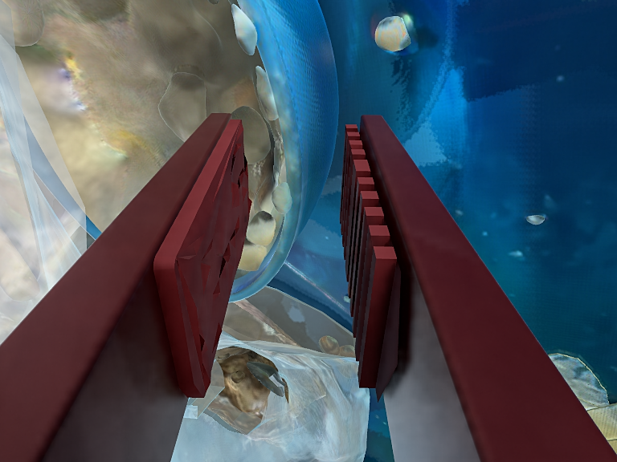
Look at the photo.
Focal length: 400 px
1. Estimate how far from the lens pixel x=531, y=39 is. Tell me briefly.
I'd say 8.6 centimetres.
2. So how far away from us is pixel x=614, y=268 in this picture? Tell me briefly.
The camera is 10.2 centimetres from pixel x=614, y=268.
3. Give the depth of pixel x=480, y=103 relative to the camera. Tell me briefly.
The camera is 9.9 centimetres from pixel x=480, y=103.
4. Pixel x=338, y=154 from pixel x=79, y=11, distance? Tell me briefly.
approx 8.3 centimetres
5. depth of pixel x=473, y=63
Tell me briefly.
9.5 centimetres or so.
6. Looking at this photo, what's the depth of pixel x=72, y=454? Tell me briefly.
It's about 2.4 centimetres away.
7. What's the camera depth reading for pixel x=79, y=11? Tell me briefly.
It's 10.8 centimetres away.
